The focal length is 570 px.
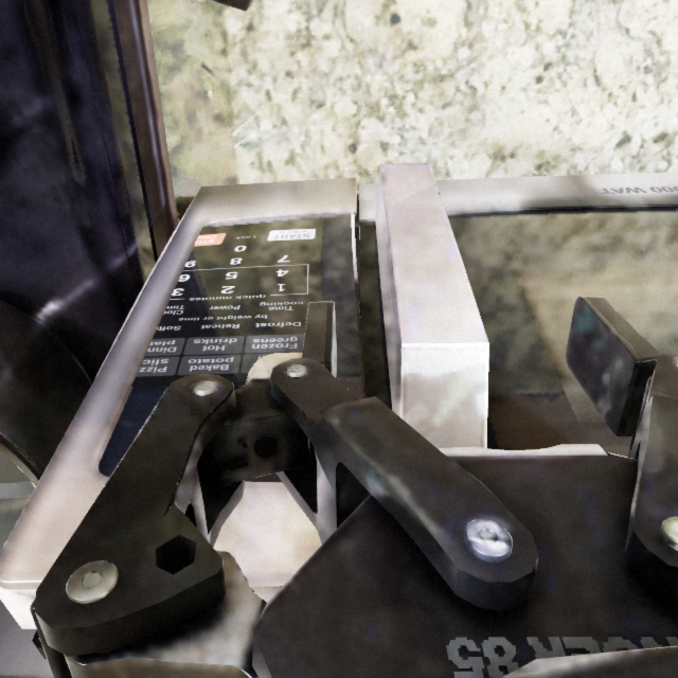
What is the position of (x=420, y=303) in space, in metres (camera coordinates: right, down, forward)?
(0.024, -0.011, 0.171)

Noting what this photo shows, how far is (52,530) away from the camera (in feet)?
0.493

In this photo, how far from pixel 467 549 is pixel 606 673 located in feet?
0.107

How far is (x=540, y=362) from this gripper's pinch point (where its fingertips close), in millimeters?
50

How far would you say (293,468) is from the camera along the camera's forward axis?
0.122 meters

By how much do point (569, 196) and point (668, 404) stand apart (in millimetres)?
240

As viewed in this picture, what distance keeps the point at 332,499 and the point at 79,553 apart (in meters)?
0.041

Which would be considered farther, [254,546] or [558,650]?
[254,546]

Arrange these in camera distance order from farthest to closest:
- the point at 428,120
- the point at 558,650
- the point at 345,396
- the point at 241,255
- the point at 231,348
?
the point at 428,120, the point at 241,255, the point at 231,348, the point at 345,396, the point at 558,650

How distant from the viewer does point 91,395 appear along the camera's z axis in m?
0.194

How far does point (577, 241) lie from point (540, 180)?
7.6 cm

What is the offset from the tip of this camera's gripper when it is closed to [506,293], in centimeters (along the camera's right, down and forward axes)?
(3.8, -1.4, 6.6)

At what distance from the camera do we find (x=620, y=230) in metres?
0.280

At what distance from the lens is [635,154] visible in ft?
1.189

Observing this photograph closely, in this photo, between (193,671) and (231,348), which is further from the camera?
(231,348)

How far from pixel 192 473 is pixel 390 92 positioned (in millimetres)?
304

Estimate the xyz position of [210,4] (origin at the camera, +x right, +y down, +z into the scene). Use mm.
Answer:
(-71, -184, 316)

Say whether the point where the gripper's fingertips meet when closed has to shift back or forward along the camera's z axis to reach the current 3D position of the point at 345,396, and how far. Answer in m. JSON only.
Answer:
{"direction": "back", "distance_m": 0.060}

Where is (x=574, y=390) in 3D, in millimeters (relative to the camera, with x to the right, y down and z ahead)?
(77, 17, 187)

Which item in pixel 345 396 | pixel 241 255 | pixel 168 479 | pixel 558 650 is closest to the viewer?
pixel 558 650

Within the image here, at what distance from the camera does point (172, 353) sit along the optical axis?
0.211 m

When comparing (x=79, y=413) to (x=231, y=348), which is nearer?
(x=79, y=413)

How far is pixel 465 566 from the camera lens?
69 millimetres

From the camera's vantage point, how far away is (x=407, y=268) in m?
0.187

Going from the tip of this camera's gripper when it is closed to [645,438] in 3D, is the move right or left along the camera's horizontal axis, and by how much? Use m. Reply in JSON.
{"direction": "right", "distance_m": 0.018}

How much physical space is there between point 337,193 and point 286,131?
67 mm

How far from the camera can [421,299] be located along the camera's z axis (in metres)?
0.172
